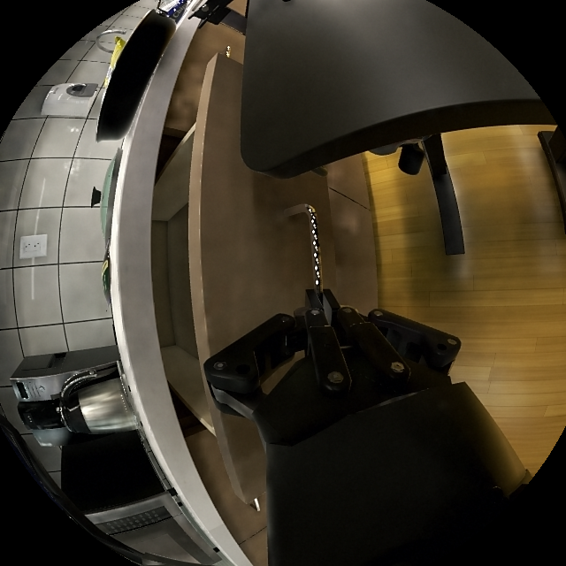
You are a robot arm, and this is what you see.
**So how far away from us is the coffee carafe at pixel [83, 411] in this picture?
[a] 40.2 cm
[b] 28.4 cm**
b

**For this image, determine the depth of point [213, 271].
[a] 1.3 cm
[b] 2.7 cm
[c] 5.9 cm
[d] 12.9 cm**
d

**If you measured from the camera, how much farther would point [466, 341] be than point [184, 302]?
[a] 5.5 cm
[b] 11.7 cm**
b

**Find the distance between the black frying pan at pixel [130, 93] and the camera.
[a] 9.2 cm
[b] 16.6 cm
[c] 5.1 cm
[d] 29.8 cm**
b

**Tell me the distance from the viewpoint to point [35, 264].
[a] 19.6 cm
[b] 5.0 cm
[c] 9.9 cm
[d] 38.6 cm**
d

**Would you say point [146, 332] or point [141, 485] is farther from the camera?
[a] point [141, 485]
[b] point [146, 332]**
a

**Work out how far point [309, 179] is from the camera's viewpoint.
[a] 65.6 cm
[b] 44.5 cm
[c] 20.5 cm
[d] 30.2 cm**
c

